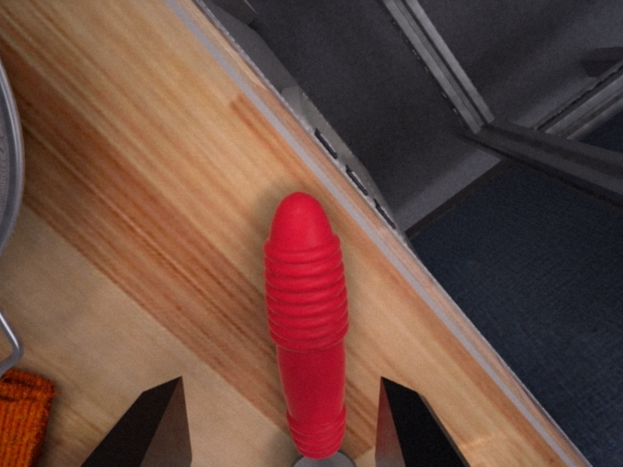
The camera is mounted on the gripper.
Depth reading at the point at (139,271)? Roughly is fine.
Roughly 13 centimetres.
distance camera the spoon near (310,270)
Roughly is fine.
It's about 11 centimetres away.
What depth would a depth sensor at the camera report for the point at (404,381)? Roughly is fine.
Around 15 centimetres.
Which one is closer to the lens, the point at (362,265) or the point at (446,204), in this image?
The closer one is the point at (362,265).
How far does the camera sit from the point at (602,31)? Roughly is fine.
About 78 centimetres.
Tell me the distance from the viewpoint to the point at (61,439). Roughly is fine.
The depth is 16 centimetres.
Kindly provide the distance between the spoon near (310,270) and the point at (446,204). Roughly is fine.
The distance is about 65 centimetres.
